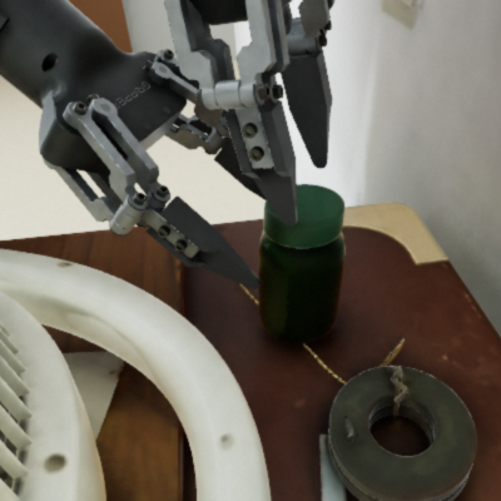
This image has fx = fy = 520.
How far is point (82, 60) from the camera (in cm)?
24.1
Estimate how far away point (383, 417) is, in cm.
26.4
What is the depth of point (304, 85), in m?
0.260
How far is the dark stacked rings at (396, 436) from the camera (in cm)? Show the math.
True span ≈ 7.0 cm
Opposite edges: (346, 383), (455, 497)
Span in the image = sqrt((455 - 346)^2 + (497 - 383)^2) = 158 px
Depth = focal length * true span / span in the image = 520 * 7.0 / 158 = 23.0 cm
